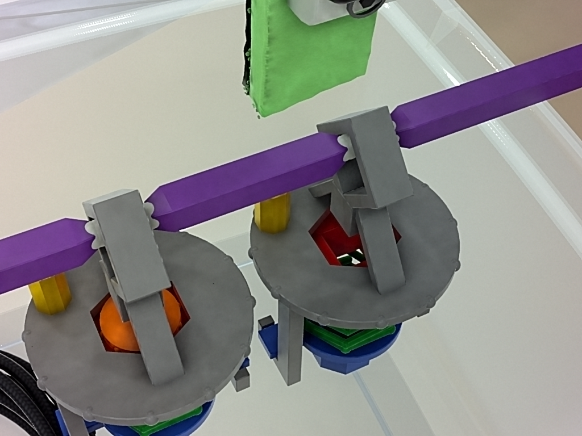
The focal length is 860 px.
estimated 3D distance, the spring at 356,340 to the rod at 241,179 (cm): 9
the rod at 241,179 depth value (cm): 22
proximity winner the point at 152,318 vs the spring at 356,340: point at 152,318
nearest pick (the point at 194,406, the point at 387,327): point at 194,406
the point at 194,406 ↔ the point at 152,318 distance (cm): 3
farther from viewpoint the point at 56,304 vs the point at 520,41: point at 520,41
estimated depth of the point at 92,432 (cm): 30
